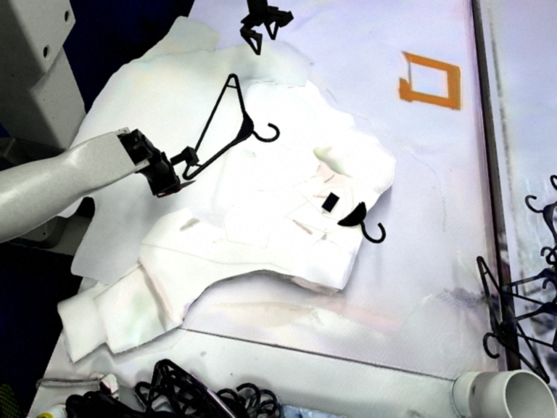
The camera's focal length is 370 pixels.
Operator: How far does pixel [130, 122] lie from the point of view of this shot?
Robot: Depth: 116.8 cm.
Operator: depth of the black hanger seen at [246, 130]
Robot: The camera is 115.1 cm from the black hanger seen at [246, 130].
Operator: Determine whether the hangers seen at [497, 331] is positioned at a distance of less than 80 cm from the camera. (Y/N)
Robot: N
Operator: Which is the closer of the two, pixel [222, 411] or pixel [243, 216]?
Robot: Pixel [222, 411] is in front.
Operator: Check whether the distance from the camera to pixel [318, 91] exceeds 200 cm. (Y/N)
Robot: N
Operator: depth of the white cloth seen at [320, 226]
Robot: I'd estimate 108.2 cm.
